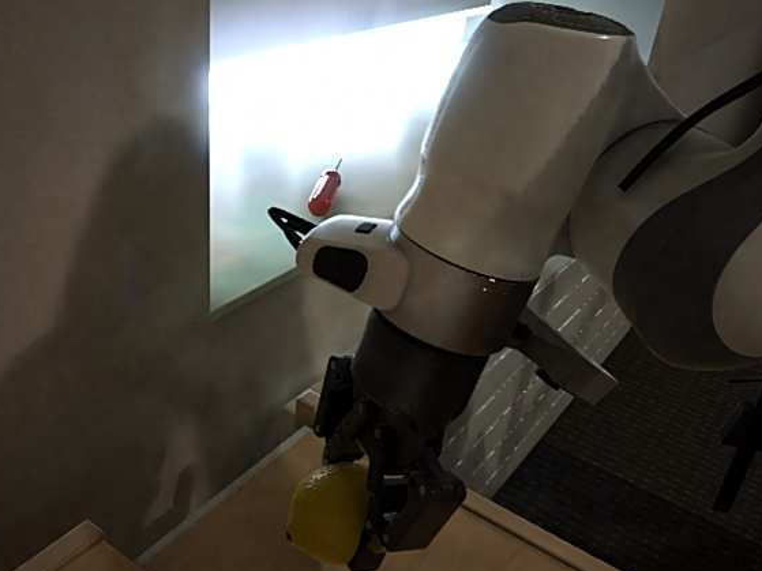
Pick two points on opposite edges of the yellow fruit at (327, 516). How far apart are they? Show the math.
Physical span ≈ 6.3 cm
Edge pixels: (319, 561), (337, 463)
Span in the image = √((337 − 319)² + (561 − 463)²) = 100 px
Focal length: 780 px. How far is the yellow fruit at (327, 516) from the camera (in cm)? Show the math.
Distance = focal length × physical span / span in the image = 780 × 6.3 / 100 = 49.1 cm
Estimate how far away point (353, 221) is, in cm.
47.0
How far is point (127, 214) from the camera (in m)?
0.594
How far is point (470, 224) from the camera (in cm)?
39.5
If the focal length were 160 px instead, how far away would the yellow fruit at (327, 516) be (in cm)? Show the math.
Distance = focal length × physical span / span in the image = 160 × 6.3 / 100 = 10.1 cm
